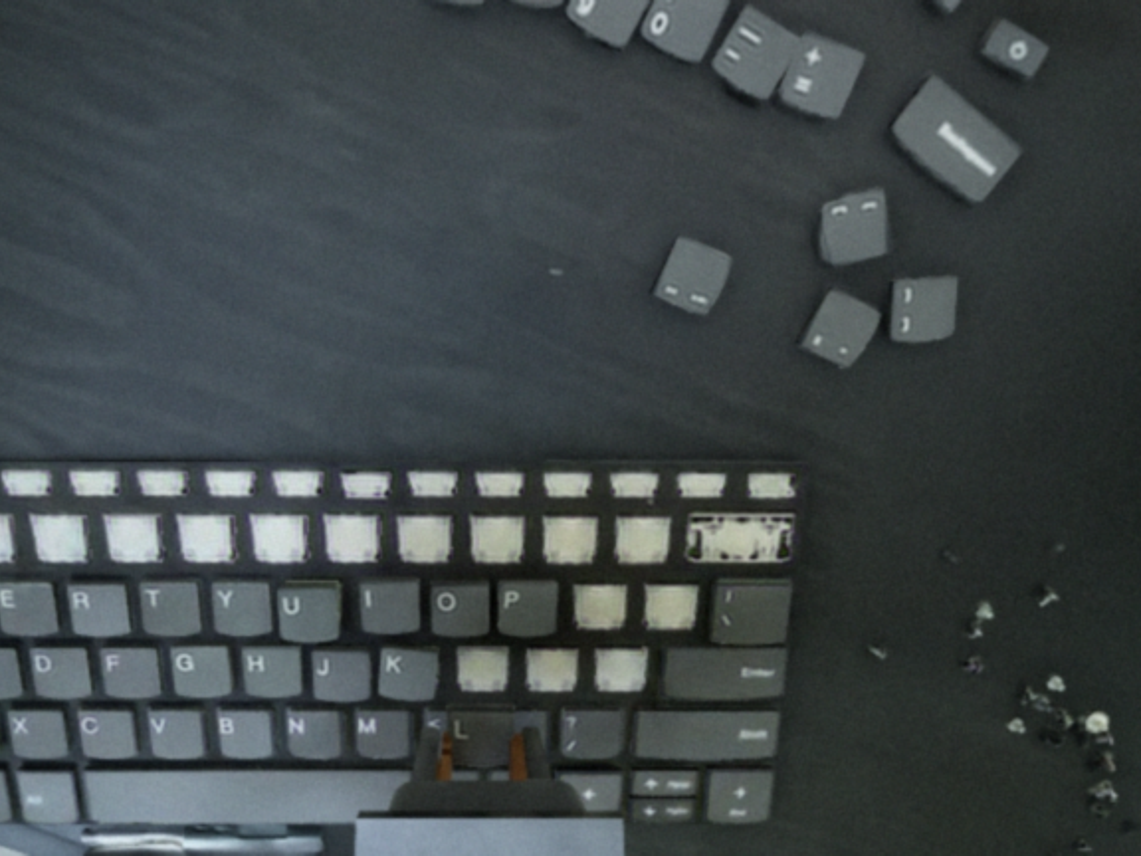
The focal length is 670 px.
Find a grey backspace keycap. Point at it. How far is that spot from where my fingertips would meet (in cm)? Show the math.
Where the fingertips would meet: at (480, 758), depth: about 15.7 cm
Grey backspace keycap: at (971, 159), depth: about 15.3 cm
Ahead = object depth - fingertip depth = 15.3 - 15.7 = -0.4 cm
Right of the fingertips: about 11.3 cm
Down from the fingertips: about -14.0 cm
Straight-line distance = sqrt(ahead^2 + right^2 + down^2) = sqrt((-0.4)^2 + 11.3^2 + (-14.0)^2) = 18.0 cm
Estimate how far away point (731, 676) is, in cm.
18.0
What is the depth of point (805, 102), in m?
0.151
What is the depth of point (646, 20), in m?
0.147
